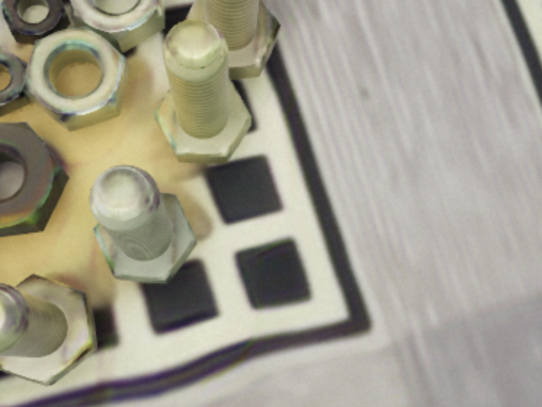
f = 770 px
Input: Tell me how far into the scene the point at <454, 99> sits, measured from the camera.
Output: 6.9 inches
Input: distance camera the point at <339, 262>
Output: 6.6 inches
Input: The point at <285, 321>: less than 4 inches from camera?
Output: nope
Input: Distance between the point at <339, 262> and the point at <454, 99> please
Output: 1.9 inches
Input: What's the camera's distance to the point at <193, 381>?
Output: 6.3 inches
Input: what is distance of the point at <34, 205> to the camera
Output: 6.1 inches
